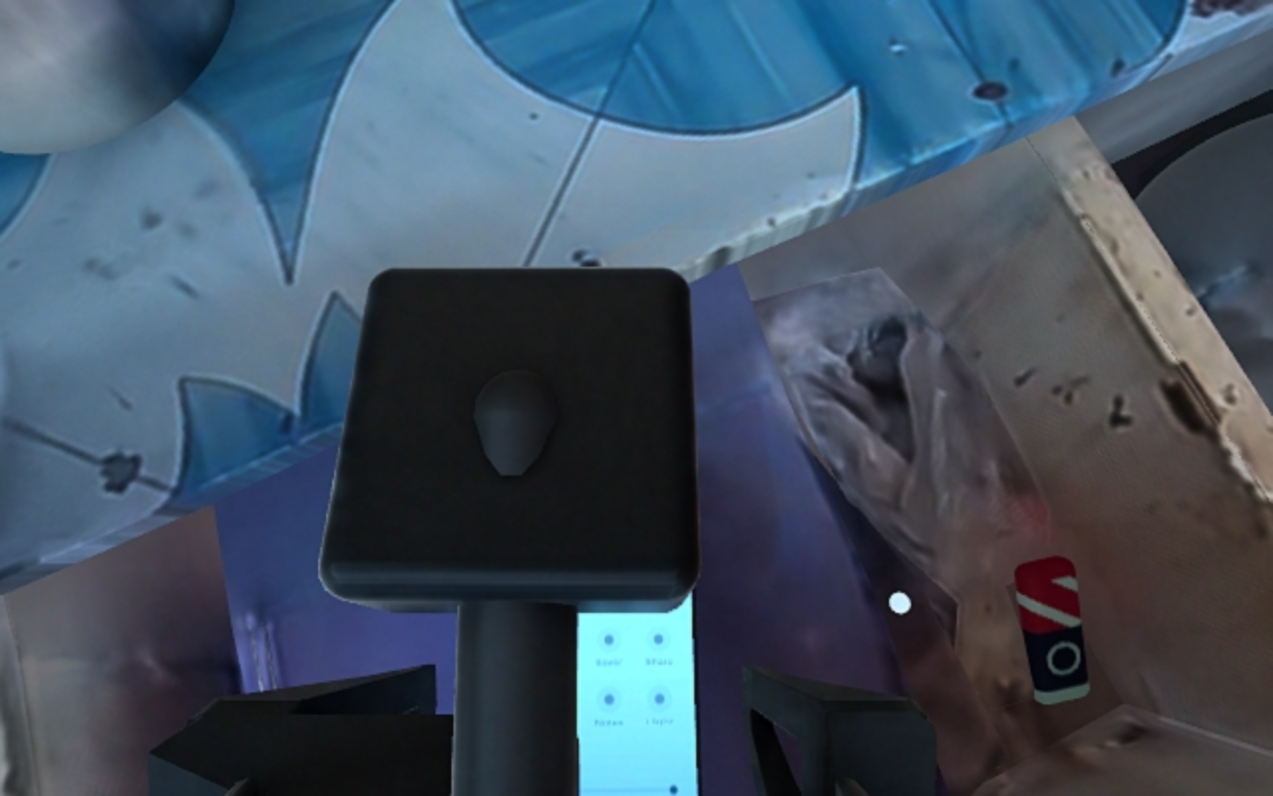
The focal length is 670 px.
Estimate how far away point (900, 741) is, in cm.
12.1
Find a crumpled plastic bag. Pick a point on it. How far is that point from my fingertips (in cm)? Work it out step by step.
Where the fingertips would meet: pixel (589, 686), depth ≈ 19.5 cm
Crumpled plastic bag: pixel (870, 381), depth ≈ 25.3 cm
Forward = object depth - fingertip depth = 25.3 - 19.5 = 5.8 cm
Right of the fingertips ≈ 10.2 cm
Down from the fingertips ≈ -9.1 cm
Straight-line distance = sqrt(forward^2 + right^2 + down^2) = sqrt(5.8^2 + 10.2^2 + (-9.1)^2) = 14.8 cm
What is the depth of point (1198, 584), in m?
0.214
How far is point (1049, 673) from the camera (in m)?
0.268
